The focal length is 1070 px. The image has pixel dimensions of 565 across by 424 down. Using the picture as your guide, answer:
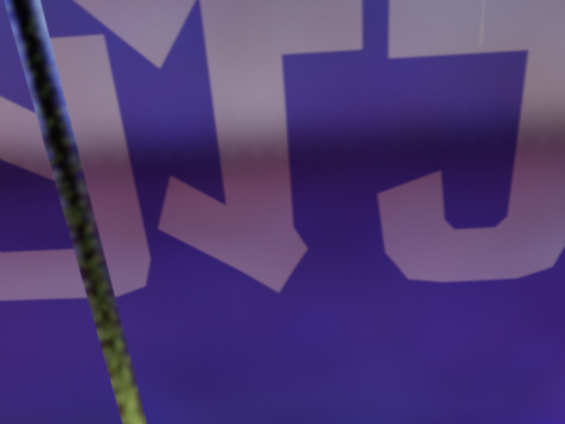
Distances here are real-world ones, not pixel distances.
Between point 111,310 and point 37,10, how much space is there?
46.8cm

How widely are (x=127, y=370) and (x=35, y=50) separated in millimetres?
557

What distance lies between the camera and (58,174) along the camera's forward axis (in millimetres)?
1259

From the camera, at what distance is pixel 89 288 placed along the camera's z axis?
4.576ft

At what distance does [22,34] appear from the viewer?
3.677ft

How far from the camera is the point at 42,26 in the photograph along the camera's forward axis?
3.700 ft

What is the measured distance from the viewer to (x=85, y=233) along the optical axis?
1.32 m

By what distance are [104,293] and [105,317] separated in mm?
46

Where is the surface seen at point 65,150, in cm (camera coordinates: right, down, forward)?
(-25.1, -7.2, 123.3)

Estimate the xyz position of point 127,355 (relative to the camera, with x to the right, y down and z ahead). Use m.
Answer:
(-0.220, 0.203, 1.508)

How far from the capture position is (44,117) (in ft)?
3.93

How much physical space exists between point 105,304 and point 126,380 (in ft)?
0.55

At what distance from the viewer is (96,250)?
53.24 inches

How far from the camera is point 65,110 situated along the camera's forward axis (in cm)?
120.6

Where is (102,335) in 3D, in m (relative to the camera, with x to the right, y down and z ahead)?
(-0.248, 0.171, 1.463)

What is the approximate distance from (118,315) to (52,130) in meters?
0.34

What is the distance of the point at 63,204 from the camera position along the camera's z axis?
1.30 meters

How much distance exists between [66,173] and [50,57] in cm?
15.6
